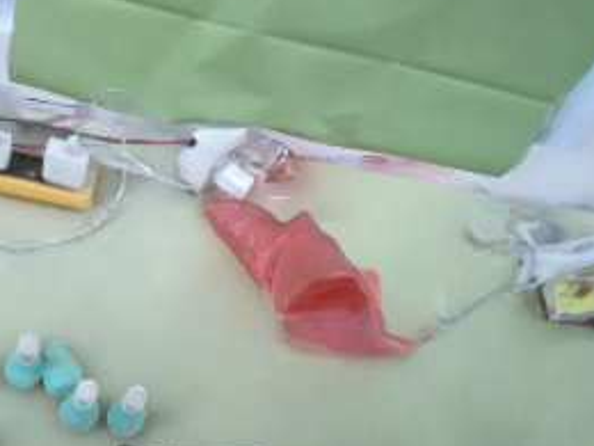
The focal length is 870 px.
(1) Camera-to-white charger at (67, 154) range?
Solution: about 951 mm
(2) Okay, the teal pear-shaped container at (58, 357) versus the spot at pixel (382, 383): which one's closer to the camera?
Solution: the teal pear-shaped container at (58, 357)
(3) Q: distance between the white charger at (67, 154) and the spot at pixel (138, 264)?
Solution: about 148 mm
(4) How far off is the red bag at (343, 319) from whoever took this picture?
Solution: about 1039 mm
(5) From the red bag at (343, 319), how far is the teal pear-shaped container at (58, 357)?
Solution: about 330 mm
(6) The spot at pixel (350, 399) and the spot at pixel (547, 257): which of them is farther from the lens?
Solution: the spot at pixel (547, 257)
